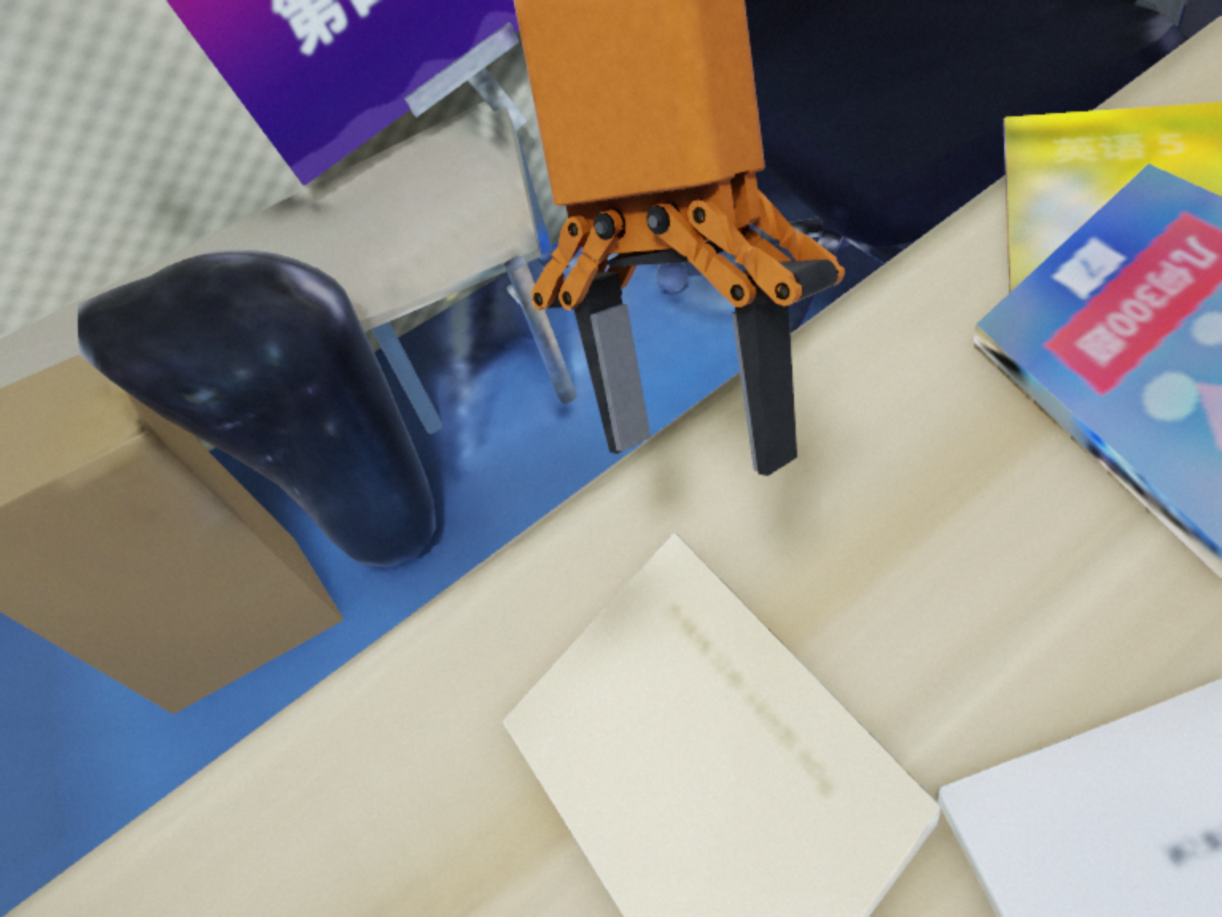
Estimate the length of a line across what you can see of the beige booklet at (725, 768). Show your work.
Physical size ≈ 13.3 cm
Opposite edges: (604, 886), (817, 679)
Size in the image = √((817 − 604)² + (886 − 679)²) = 297 px
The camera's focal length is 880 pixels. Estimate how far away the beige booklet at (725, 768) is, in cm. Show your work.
Depth = focal length × physical size ÷ size in the image = 880 × 13.3 ÷ 297 = 39.4 cm
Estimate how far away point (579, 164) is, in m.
0.34
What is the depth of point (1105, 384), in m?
0.48
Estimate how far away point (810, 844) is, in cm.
37.4
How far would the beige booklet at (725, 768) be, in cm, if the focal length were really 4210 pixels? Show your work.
Depth = focal length × physical size ÷ size in the image = 4210 × 13.3 ÷ 297 = 188.5 cm
